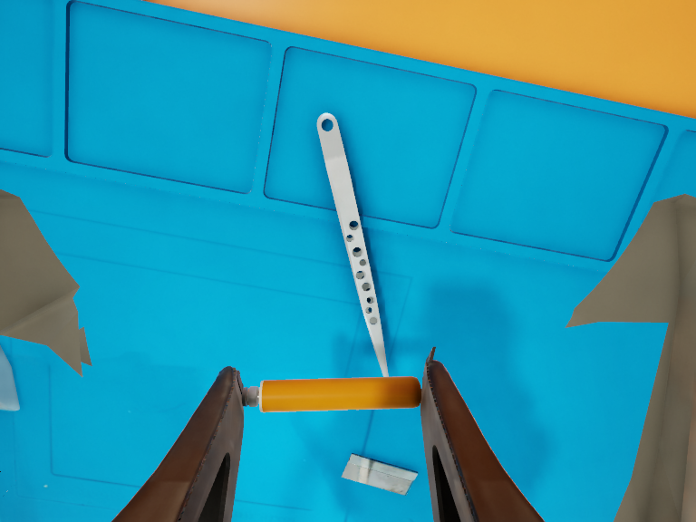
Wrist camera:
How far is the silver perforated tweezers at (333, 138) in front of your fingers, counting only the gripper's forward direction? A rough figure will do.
Approximately 10 cm

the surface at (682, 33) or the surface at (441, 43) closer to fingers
The surface at (441, 43)

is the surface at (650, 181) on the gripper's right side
Yep

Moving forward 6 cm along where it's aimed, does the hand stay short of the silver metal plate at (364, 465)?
Nope

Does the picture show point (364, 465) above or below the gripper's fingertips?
Below

